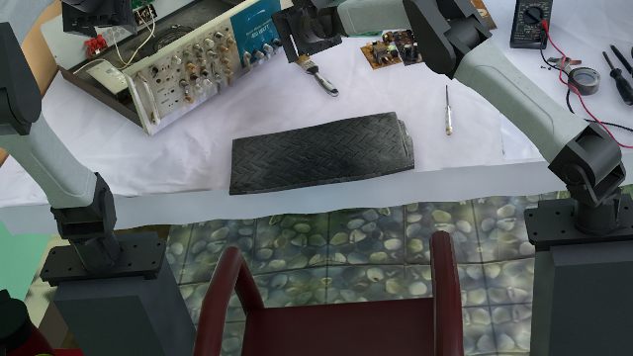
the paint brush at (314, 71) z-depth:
1.6 metres
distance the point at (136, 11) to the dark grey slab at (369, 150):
0.7 metres
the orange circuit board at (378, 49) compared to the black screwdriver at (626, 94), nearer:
The black screwdriver
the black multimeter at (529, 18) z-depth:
1.5 metres
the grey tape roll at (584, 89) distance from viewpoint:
1.4 metres
